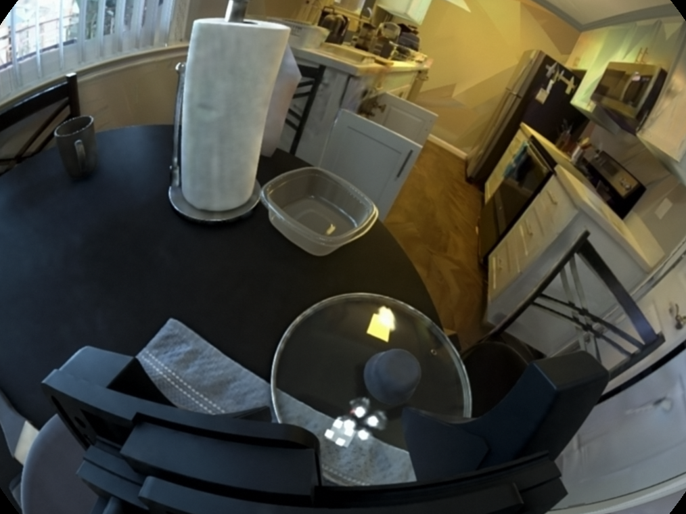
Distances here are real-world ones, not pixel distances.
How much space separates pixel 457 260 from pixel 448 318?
52.9 cm

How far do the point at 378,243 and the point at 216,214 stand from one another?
0.28m

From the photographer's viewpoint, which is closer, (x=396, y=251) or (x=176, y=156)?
(x=176, y=156)

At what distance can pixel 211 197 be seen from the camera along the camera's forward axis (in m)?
0.40

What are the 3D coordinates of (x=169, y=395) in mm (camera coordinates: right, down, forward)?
(-183, 146, 238)

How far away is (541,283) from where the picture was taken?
2.337 feet

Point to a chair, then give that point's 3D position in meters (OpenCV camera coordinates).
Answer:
(492,375), at (0.436, 0.344, 0.705)

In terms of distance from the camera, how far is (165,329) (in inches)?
11.02

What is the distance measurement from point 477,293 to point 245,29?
5.884ft

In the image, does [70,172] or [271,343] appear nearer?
[271,343]

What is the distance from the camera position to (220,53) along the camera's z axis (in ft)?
0.80

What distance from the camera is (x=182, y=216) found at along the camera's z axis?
40.0 cm

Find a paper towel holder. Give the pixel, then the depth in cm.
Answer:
(249, 207), 44.9 cm

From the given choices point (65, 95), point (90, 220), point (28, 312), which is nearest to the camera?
point (28, 312)

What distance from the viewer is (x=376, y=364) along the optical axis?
0.29 meters

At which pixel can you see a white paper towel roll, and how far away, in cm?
(220,102), 29.0 cm

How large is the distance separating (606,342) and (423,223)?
1.50 metres

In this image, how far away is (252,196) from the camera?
0.47 metres

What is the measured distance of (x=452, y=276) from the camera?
169.3 centimetres

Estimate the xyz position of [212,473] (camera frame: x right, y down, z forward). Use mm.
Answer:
(-17, 28, 27)

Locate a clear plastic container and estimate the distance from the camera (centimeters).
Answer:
[297,199], 51.9 centimeters

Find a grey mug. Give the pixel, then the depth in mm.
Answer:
(75, 157), 343 mm
